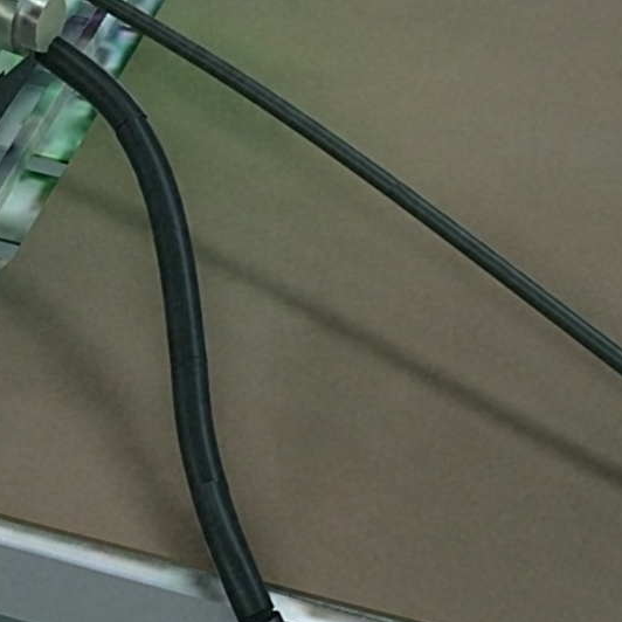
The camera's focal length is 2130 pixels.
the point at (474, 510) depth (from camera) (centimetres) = 56
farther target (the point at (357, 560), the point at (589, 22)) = point at (589, 22)
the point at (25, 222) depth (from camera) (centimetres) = 64
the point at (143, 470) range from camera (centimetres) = 56
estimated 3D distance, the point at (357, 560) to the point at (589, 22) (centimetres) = 25
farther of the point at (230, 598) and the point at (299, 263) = point at (299, 263)
